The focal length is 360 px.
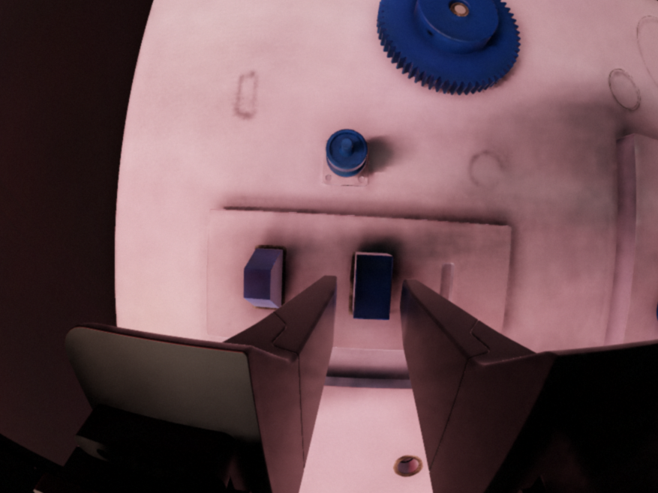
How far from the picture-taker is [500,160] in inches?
5.21

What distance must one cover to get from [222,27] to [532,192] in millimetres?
154

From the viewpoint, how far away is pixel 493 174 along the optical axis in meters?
0.133

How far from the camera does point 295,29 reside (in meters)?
0.134

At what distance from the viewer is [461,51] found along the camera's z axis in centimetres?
11.9

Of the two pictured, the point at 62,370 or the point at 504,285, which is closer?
the point at 504,285

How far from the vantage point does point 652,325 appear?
0.118 meters

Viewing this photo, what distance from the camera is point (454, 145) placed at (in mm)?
133

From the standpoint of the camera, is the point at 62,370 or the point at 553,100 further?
the point at 62,370

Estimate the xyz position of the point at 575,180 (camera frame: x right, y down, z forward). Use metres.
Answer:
(0.110, -0.029, 0.131)

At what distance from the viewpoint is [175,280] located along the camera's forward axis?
5.56 inches

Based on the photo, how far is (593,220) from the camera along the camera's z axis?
13.1cm

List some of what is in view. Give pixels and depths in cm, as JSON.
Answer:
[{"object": "blue disc", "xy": [470, 43], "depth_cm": 11.2}, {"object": "blue block", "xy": [270, 280], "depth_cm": 11.2}, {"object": "blue stepped cylinder", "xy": [348, 142], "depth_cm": 10.2}]

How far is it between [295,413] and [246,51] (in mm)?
140

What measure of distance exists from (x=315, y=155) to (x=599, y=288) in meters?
0.142

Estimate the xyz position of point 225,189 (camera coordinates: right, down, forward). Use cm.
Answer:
(-4.2, -2.3, 13.8)

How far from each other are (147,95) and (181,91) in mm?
18
